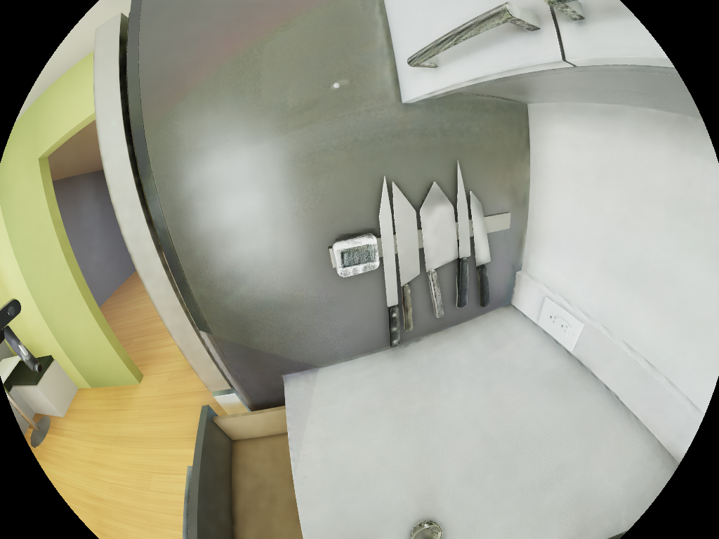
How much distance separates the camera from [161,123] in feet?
0.91

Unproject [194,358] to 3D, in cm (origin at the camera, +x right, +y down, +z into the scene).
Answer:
(-37.4, 20.2, 48.0)

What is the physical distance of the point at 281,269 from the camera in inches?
17.11

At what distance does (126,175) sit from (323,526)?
64.9 cm

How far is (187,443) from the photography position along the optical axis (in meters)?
1.12

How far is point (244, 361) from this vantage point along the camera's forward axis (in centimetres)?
49.8

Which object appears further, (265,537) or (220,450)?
(220,450)

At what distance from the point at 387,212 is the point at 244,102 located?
0.29 meters

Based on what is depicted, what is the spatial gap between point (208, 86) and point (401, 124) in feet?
1.05

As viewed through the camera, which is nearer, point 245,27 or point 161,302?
point 245,27

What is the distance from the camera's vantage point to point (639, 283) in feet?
0.87

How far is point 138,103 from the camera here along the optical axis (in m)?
0.24

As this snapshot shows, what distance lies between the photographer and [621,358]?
29.0 centimetres

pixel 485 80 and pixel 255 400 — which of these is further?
pixel 255 400

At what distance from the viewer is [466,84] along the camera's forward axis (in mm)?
224

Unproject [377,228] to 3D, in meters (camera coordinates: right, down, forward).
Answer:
(0.031, -0.072, 0.448)

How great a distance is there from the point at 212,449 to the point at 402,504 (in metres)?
0.45
